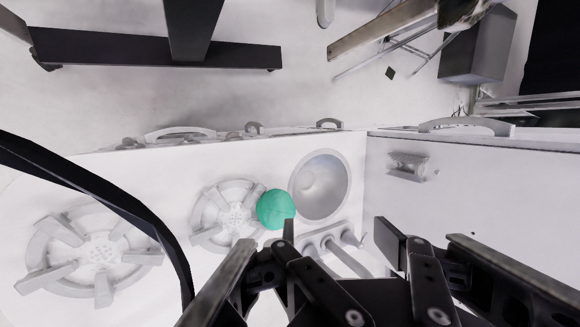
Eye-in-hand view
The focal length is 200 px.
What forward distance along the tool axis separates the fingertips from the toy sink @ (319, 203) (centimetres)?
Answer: The toy sink @ (319, 203): 30.4 cm.
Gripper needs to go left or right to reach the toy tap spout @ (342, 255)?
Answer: Right, that's it.
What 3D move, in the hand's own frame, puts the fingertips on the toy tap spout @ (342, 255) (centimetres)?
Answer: Move 6.5 cm right, 15.3 cm down and 20.0 cm forward.
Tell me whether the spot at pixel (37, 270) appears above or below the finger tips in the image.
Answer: The spot at pixel (37, 270) appears below the finger tips in the image.
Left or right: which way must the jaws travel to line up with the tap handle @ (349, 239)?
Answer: The answer is right.
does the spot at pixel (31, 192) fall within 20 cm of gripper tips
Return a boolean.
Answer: false
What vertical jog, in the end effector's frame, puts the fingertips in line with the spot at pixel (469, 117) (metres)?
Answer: The up/down offset of the spot at pixel (469, 117) from the tool axis, in the gripper's frame, is 0.099 m up.
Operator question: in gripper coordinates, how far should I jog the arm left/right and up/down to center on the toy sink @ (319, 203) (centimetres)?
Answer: Move 3.2 cm right and 8.7 cm down.
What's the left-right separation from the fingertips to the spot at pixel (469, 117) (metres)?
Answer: It's 0.242 m right.
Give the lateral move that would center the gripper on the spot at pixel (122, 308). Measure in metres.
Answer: 0.277 m left.
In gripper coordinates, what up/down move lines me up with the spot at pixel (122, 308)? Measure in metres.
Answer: The gripper's vertical error to the spot at pixel (122, 308), expressed in its own frame, is 0.175 m down.
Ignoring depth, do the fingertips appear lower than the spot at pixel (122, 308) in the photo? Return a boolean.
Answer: False.
